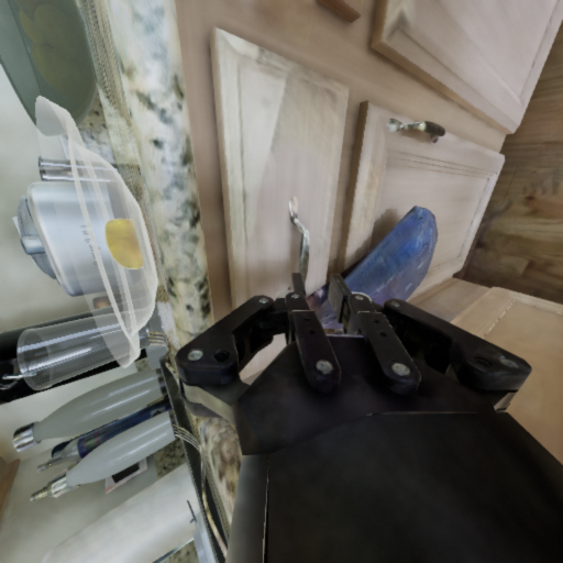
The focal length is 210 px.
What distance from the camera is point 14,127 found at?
477 mm

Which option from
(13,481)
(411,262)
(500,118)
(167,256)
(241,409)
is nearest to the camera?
(241,409)

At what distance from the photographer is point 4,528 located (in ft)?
1.880

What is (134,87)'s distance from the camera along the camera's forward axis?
0.109m

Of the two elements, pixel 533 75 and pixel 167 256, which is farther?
pixel 533 75

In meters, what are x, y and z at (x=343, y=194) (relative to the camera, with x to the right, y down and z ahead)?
(0.080, -0.112, 0.274)

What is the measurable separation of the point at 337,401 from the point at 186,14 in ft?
0.765

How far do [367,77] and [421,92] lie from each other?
0.121 meters

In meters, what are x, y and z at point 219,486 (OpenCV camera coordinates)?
(-0.051, 0.167, 0.173)

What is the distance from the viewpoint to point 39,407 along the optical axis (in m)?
0.685

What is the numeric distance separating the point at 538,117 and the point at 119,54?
3.017 feet

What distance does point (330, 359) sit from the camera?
73 millimetres

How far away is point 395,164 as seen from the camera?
29.0 centimetres

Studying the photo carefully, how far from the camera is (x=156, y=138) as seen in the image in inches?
4.63

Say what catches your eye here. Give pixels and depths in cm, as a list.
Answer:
- clear round dish (130, 288): 15.4 cm
- clear container (39, 353): 31.3 cm
- pale grey bottle (143, 439): 55.0 cm

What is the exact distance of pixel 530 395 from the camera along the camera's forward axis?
0.940 feet

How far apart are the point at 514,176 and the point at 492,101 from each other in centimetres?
37.0

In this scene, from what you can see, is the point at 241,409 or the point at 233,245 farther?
the point at 233,245
